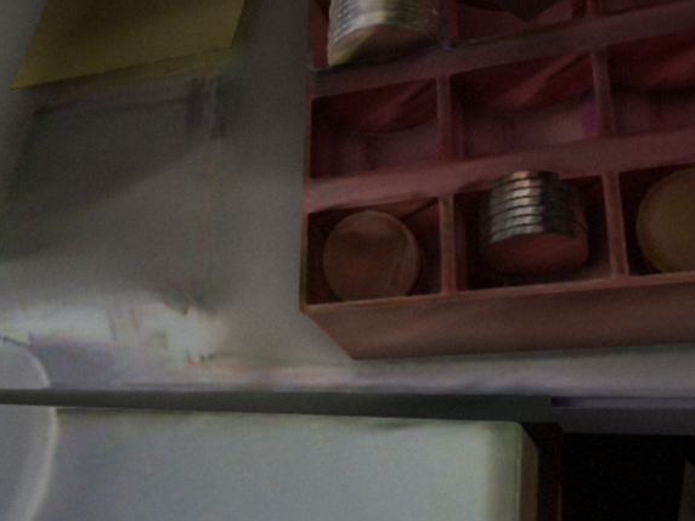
<question>The surface at (376, 74) or the surface at (560, 303), which one's closer? Use a full sentence.</question>
<answer>Of the two, the surface at (560, 303) and the surface at (376, 74), the one nearest the camera is the surface at (560, 303).</answer>
<question>Between the surface at (673, 279) and the surface at (430, 250), which is further from where the shot was taken? Use a full sentence.</question>
<answer>Of the surface at (430, 250) and the surface at (673, 279), the one farther from the camera is the surface at (430, 250).</answer>
<question>camera to the surface at (403, 73) distance pls
Answer in cm. Use a full sentence.</question>
<answer>The z-distance from the camera to the surface at (403, 73) is 16.1 centimeters.</answer>
<question>Are the camera and the surface at (571, 173) less than 5.9 centimeters apart?</question>
<answer>nope</answer>
<question>Please compute the straight-line distance between the surface at (430, 250) and the surface at (540, 185). Answer in cm. Use a full sentence.</question>
<answer>The estimated distance from the surface at (540, 185) to the surface at (430, 250) is 2.9 centimeters.</answer>
<question>What distance separates the surface at (540, 185) from the camera, in cm? Use a full sentence.</question>
<answer>The surface at (540, 185) has a depth from the camera of 13.8 centimeters.</answer>
<question>Measure how far the surface at (560, 303) and the surface at (376, 74) are from each other. Answer in cm. Reply in plain English.</question>
<answer>Straight-line distance, the surface at (560, 303) to the surface at (376, 74): 6.1 centimeters.</answer>
